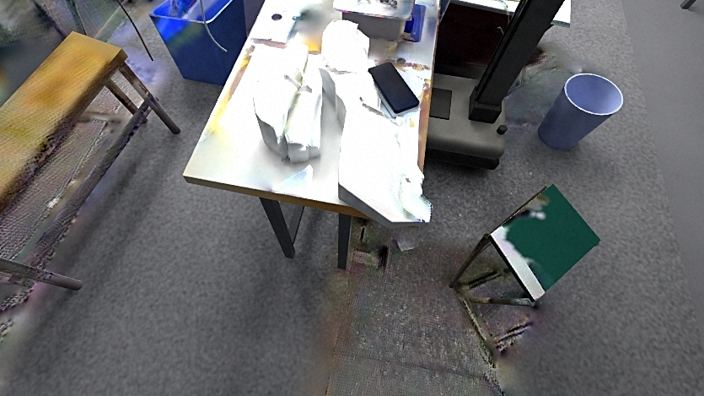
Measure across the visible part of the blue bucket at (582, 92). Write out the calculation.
Actual size ≈ 25.8 cm
Edge pixels: (560, 90), (592, 130)
Size in pixels = √((592 − 560)² + (130 − 90)²) = 51 px
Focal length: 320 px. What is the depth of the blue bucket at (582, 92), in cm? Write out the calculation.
Distance from the camera = focal length × actual size ÷ size in pixels = 320 × 25.8 ÷ 51 = 161.9 cm
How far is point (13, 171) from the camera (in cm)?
111.7
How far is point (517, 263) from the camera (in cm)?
101.1
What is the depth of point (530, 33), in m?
1.178
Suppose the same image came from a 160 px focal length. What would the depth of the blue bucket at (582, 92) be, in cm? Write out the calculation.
Distance from the camera = focal length × actual size ÷ size in pixels = 160 × 25.8 ÷ 51 = 80.9 cm
